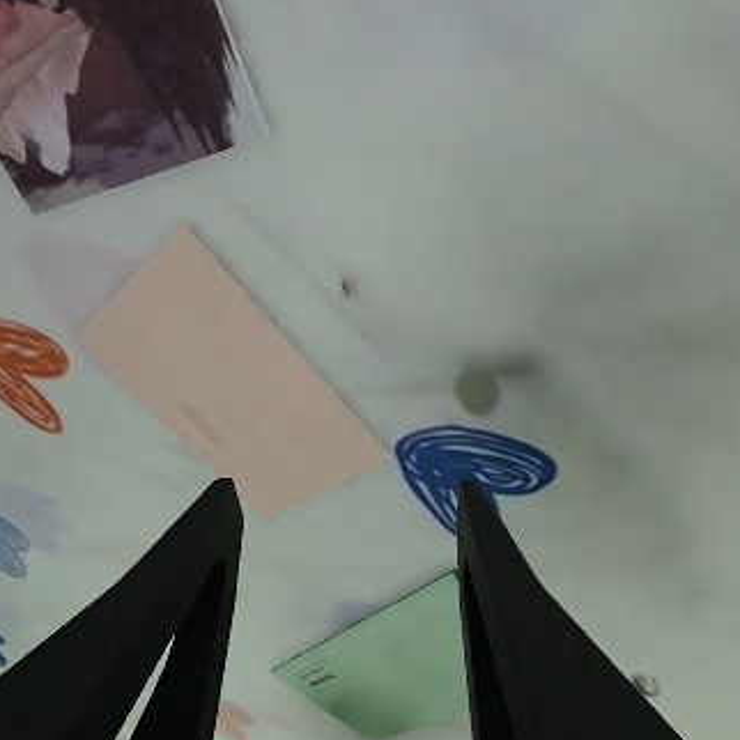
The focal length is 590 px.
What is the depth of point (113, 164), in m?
0.24
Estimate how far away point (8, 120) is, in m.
0.24
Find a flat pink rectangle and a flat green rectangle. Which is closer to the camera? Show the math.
Flat pink rectangle: pixel (251, 384), depth ~ 29.3 cm
Flat green rectangle: pixel (382, 697), depth ~ 43.3 cm
Compare the depths: 29.3 < 43.3
Closer: flat pink rectangle
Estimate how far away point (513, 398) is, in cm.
26.0
